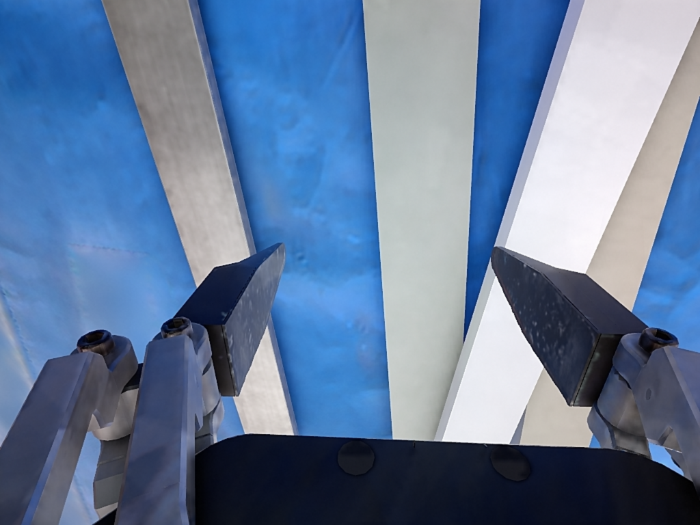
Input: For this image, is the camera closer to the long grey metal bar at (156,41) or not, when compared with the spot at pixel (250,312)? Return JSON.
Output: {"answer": false}
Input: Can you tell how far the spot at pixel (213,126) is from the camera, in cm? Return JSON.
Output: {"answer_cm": 17.2}
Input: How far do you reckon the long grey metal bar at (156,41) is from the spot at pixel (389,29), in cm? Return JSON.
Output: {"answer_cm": 10.2}
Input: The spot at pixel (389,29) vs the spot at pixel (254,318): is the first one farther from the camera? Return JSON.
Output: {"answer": true}
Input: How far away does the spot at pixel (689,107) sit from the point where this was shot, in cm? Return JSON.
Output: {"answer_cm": 15.8}
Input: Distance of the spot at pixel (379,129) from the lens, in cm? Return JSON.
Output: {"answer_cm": 16.7}
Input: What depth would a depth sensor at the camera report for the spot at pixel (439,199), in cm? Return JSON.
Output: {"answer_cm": 18.0}
